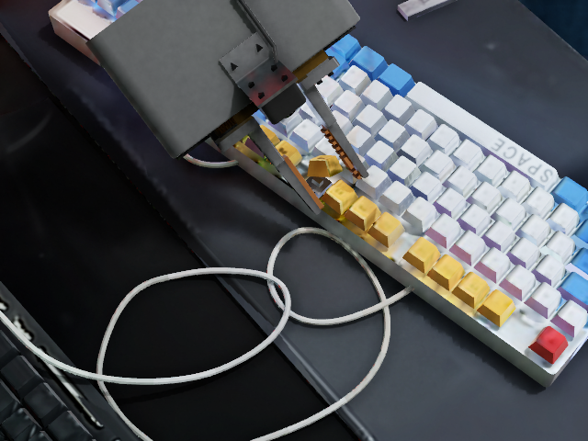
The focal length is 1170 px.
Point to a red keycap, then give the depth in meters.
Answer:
(551, 348), 0.662 meters

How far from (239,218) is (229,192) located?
20 millimetres

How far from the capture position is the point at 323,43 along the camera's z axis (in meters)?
0.67

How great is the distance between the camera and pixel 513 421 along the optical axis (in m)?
0.68

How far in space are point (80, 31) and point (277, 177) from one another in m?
0.18

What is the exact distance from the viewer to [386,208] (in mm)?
728

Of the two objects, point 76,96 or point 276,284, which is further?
point 76,96

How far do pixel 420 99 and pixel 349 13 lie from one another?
106 mm

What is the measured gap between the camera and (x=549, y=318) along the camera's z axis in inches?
27.15

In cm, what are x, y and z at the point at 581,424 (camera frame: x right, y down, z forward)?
(16.7, 11.8, 67.8)

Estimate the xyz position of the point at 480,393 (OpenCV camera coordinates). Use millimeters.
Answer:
(110, 102, 688)

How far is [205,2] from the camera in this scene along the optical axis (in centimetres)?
66.0

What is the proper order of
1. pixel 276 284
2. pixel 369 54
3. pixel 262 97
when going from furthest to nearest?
pixel 369 54
pixel 276 284
pixel 262 97

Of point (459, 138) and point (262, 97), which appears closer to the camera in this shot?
point (262, 97)

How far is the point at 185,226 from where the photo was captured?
747 mm

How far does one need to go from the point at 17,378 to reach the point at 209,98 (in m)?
0.19

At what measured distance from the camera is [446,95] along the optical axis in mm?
790

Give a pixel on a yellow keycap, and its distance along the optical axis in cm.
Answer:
(333,195), 71.4 cm

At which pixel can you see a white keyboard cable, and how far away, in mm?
[276, 251], 733 mm

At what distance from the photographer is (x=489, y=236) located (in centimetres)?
70.4
